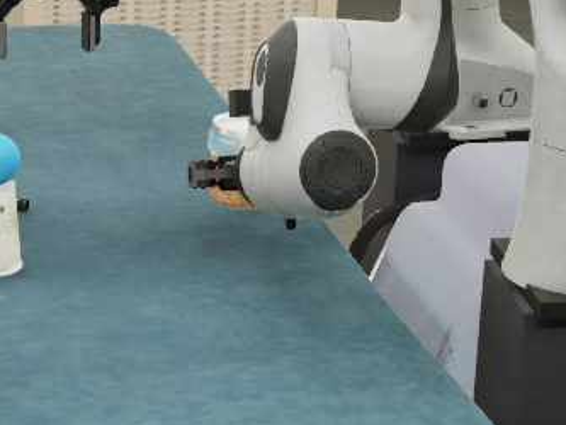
> What is the distance between the camera and the point at (145, 201)? No need to be exact. Reply in plain English.
That's 2.6 m.
> Depth of the point at (203, 368) from the viewer? No need to be exact. Reply in plain English.
The depth is 2.2 m.
> How far is the point at (403, 160) from where the picture was taken? No need to be exact. Reply in plain English.
It's 2.8 m away.
> The point at (131, 352) is how far from the camera? No need to be exact. Reply in plain English.
About 2.2 m from the camera.
